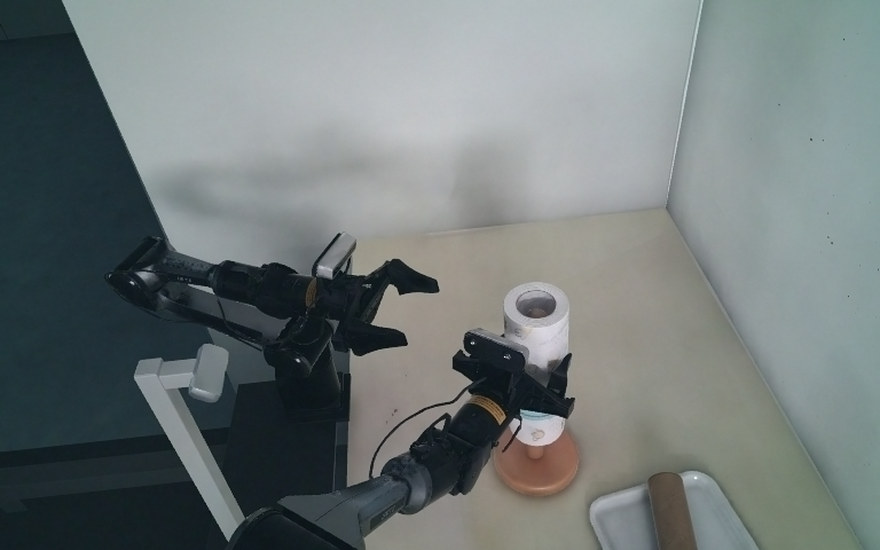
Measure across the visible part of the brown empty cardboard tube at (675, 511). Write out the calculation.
Real span: about 5.0 cm
Endpoints: (653, 515), (689, 509)
Span in pixels = sqrt((689 - 653)^2 + (515 - 509)^2) = 36 px
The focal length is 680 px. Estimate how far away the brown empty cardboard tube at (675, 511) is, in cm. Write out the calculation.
Depth = focal length * real span / span in pixels = 680 * 5.0 / 36 = 94.4 cm
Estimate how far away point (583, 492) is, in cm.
101.8
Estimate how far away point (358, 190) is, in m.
1.442
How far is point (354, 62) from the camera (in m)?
1.254
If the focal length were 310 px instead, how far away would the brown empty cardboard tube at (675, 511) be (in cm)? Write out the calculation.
Depth = focal length * real span / span in pixels = 310 * 5.0 / 36 = 43.1 cm
